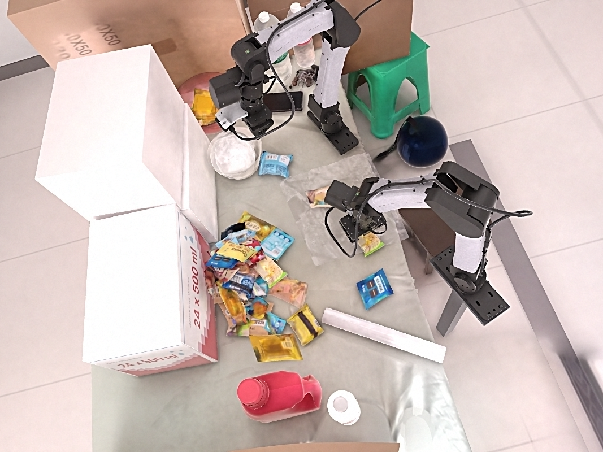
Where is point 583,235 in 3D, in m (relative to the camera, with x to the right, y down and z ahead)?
(1.050, 0.035, 1.739)

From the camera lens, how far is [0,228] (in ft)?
7.134

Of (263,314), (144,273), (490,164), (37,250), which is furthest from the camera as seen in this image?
(37,250)

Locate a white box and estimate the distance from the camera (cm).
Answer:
(129, 155), 99.3 cm

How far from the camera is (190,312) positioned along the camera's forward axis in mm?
1089

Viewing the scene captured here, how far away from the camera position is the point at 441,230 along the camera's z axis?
1522 mm

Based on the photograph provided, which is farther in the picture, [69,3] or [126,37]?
[126,37]

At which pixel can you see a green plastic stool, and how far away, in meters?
(384, 95), 1.848 meters

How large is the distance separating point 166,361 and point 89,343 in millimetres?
190

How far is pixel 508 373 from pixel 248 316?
0.945 m

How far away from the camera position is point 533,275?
1703mm

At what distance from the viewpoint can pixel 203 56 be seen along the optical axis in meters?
1.517

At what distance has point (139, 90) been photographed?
3.511 ft

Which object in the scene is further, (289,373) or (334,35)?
(334,35)

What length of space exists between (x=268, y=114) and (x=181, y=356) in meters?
0.636

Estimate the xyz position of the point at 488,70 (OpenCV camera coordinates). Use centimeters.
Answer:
(85.0, -70.5, 212.2)

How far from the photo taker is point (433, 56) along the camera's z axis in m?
2.207

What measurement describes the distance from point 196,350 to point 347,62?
1.182 m

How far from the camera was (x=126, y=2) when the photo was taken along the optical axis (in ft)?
4.265
